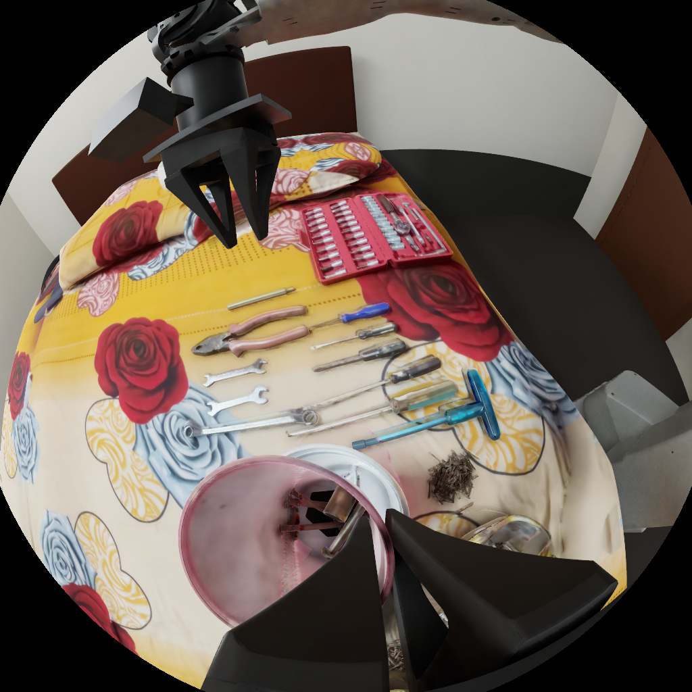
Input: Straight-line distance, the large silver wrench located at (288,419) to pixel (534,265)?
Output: 151.2 centimetres or so.
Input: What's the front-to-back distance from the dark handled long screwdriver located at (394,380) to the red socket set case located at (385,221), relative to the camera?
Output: Around 14.1 centimetres deeper.
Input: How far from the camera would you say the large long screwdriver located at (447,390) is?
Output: Maybe 31.9 centimetres.
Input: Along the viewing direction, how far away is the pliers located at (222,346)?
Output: Close to 39.1 centimetres.
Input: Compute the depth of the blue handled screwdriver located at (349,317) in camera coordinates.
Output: About 38.9 centimetres.
